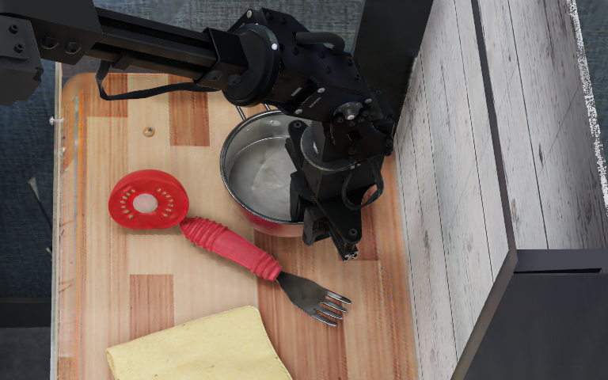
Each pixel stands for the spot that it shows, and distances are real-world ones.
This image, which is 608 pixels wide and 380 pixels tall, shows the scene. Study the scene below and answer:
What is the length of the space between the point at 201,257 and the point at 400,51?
207mm

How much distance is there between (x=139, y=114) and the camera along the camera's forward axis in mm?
1142

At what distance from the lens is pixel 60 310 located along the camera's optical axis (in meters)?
1.049

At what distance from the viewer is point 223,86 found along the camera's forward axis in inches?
33.89

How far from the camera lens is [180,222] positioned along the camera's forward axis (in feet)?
3.551

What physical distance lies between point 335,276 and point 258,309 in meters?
0.063

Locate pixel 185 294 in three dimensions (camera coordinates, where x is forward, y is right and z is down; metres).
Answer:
(1.066, -0.085, 0.074)

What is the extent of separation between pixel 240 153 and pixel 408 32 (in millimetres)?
167

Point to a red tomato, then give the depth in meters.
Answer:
[138, 203], 1.068 meters

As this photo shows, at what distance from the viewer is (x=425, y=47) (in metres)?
1.030

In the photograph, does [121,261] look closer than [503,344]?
No

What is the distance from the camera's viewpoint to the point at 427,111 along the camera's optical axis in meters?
1.021

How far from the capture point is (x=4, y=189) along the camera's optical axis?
141.8 cm

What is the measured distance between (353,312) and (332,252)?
0.050m

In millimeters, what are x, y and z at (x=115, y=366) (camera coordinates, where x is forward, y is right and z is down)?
(1024, -129, 121)

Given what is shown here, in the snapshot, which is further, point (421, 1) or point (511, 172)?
point (421, 1)

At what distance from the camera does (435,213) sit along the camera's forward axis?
99.3cm

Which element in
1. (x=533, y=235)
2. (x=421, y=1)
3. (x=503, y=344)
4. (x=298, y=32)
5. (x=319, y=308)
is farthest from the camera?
(x=319, y=308)
